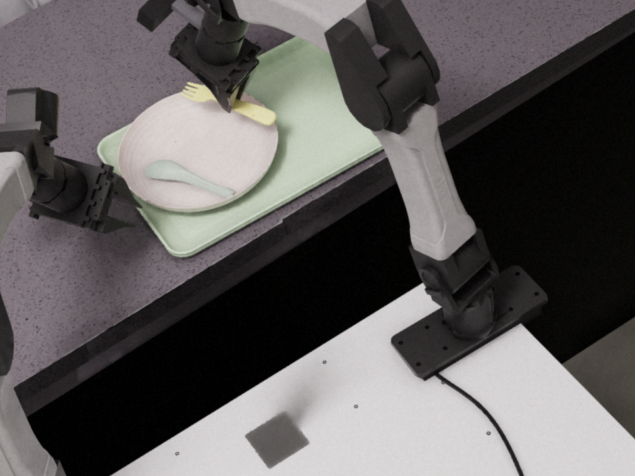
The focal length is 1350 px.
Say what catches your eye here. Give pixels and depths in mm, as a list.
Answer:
- pale green spoon [154, 171]: 1816 mm
- yellow fork [263, 119]: 1787 mm

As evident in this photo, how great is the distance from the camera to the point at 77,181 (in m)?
1.588

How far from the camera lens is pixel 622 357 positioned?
254.3cm

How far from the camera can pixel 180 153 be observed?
1.852m

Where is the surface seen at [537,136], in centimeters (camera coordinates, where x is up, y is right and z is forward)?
(15.2, 33.0, 203.6)

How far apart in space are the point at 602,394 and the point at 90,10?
45.71 inches

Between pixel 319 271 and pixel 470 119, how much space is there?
1.007 feet

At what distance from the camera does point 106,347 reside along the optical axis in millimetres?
1708

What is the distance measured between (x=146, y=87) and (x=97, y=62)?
4.05 inches

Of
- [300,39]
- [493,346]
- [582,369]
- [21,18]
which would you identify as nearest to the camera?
[493,346]

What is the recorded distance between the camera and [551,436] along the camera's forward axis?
5.294 feet

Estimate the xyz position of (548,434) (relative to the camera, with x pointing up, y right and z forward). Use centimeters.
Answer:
(-23.5, 27.6, 161.6)

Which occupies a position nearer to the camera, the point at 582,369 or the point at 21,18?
the point at 21,18

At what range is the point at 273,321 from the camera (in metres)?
1.959

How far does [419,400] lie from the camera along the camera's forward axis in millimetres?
1671

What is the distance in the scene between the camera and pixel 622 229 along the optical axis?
2.357 meters

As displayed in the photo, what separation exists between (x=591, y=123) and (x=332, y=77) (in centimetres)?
44.4

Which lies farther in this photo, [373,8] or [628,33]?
[628,33]
